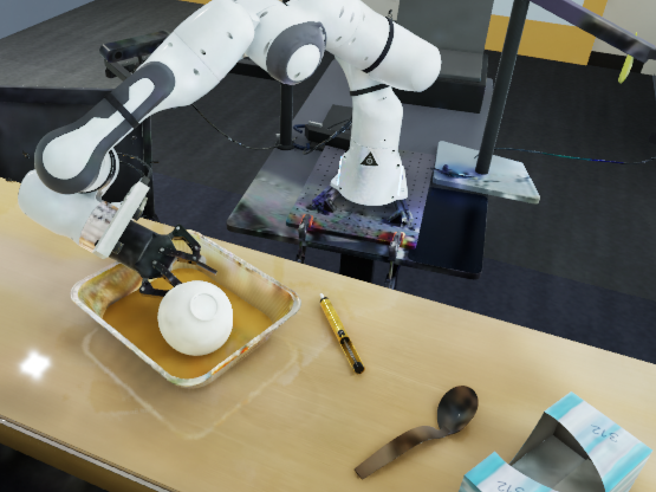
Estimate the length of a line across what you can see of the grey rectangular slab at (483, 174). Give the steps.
True size ≈ 26.2 cm
Opposite edges: (435, 161), (535, 188)
Size in pixels = √((535 − 435)² + (188 − 161)²) = 104 px
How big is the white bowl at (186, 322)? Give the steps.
True size ≈ 12.2 cm
Opposite edges: (195, 280), (195, 355)
Size in pixels = 355 − 280 = 75 px
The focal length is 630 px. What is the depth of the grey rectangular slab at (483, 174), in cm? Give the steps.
Depth = focal length × true size / size in pixels = 630 × 26.2 / 104 = 158.7 cm
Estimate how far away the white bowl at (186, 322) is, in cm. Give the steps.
Depth = focal length × true size / size in pixels = 630 × 12.2 / 75 = 102.5 cm
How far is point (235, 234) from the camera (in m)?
2.693
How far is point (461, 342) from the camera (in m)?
1.087
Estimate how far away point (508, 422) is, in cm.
95.3
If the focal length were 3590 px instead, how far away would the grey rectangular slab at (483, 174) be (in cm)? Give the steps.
Depth = focal length × true size / size in pixels = 3590 × 26.2 / 104 = 904.4 cm
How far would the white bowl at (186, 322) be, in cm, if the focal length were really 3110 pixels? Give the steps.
Depth = focal length × true size / size in pixels = 3110 × 12.2 / 75 = 505.9 cm
